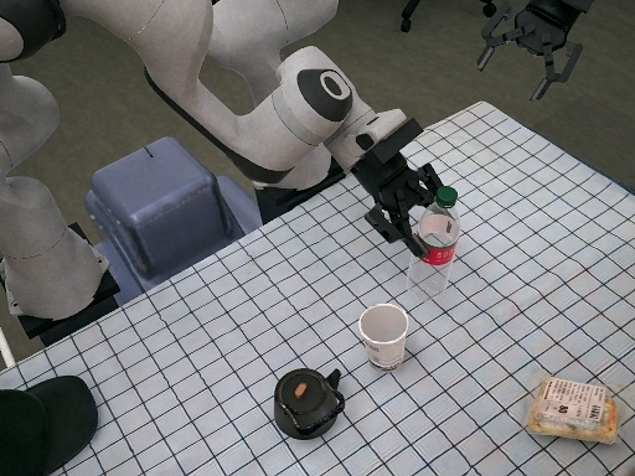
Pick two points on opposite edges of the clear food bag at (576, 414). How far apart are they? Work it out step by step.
Real span ≈ 7.9 cm
Endpoints: (573, 438), (581, 383)
Span in pixels = √((581 - 573)² + (438 - 383)²) = 56 px
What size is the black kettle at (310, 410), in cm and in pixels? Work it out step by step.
Real span ≈ 10.0 cm
Endpoints: (310, 369), (310, 440)
Span in pixels = 440 - 369 = 71 px
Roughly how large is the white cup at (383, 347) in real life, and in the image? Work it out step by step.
Real span ≈ 10.6 cm
Endpoints: (383, 304), (383, 373)
Span in pixels = 373 - 304 = 69 px
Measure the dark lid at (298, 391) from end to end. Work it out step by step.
Real span ≈ 5.9 cm
Endpoints: (281, 391), (322, 391)
Span in pixels = 322 - 281 = 41 px
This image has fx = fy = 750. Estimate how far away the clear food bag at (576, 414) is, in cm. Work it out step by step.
Distance from the camera = focal length × real span / span in pixels = 750 × 7.9 / 56 = 105.8 cm
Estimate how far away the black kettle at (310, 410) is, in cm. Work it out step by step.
Distance from the camera = focal length × real span / span in pixels = 750 × 10.0 / 71 = 105.6 cm
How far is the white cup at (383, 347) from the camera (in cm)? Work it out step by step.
Distance from the camera = focal length × real span / span in pixels = 750 × 10.6 / 69 = 115.2 cm
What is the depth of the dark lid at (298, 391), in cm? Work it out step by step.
Distance from the camera = focal length × real span / span in pixels = 750 × 5.9 / 41 = 107.9 cm
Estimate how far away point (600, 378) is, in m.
1.102
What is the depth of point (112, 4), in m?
0.815
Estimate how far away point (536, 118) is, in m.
2.702
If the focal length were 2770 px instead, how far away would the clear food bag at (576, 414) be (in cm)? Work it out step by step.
Distance from the camera = focal length × real span / span in pixels = 2770 × 7.9 / 56 = 390.8 cm
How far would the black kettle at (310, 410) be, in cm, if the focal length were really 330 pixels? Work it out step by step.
Distance from the camera = focal length × real span / span in pixels = 330 × 10.0 / 71 = 46.5 cm
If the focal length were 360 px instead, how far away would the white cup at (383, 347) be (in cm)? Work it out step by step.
Distance from the camera = focal length × real span / span in pixels = 360 × 10.6 / 69 = 55.3 cm
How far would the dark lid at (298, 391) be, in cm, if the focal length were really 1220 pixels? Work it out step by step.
Distance from the camera = focal length × real span / span in pixels = 1220 × 5.9 / 41 = 175.6 cm
